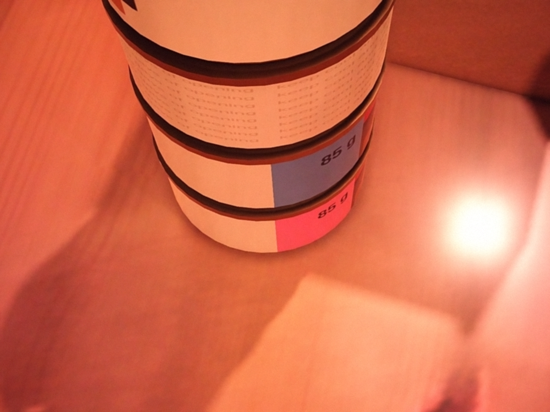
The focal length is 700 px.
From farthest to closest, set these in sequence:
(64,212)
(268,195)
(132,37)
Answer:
1. (64,212)
2. (268,195)
3. (132,37)

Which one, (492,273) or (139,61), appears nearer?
(139,61)

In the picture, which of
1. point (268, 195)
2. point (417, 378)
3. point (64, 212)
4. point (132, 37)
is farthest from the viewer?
point (64, 212)

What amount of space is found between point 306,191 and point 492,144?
0.087m

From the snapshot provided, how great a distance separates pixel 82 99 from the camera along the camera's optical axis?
0.258 meters

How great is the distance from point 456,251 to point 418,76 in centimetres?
7.0

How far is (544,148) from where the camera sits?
24.2 cm

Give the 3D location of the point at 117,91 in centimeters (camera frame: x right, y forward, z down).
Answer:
(-5.8, 25.9, -4.3)

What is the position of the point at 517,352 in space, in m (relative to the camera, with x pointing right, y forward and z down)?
(0.074, 0.212, 0.045)

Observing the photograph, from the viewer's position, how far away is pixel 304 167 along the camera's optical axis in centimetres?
17.8

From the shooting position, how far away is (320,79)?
0.483 feet

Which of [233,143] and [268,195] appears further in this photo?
[268,195]

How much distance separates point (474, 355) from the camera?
0.696ft

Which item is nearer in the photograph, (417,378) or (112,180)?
(417,378)

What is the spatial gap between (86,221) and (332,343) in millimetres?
92

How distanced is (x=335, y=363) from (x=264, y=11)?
0.403 feet

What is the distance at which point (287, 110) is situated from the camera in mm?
153

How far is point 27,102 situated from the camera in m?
0.258

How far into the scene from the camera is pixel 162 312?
22.1 centimetres

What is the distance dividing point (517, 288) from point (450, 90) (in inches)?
3.02

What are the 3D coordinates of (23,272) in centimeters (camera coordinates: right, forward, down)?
(-8.2, 22.9, 2.2)

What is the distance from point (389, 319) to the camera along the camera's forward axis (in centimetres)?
21.8

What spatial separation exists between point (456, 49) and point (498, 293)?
0.085m
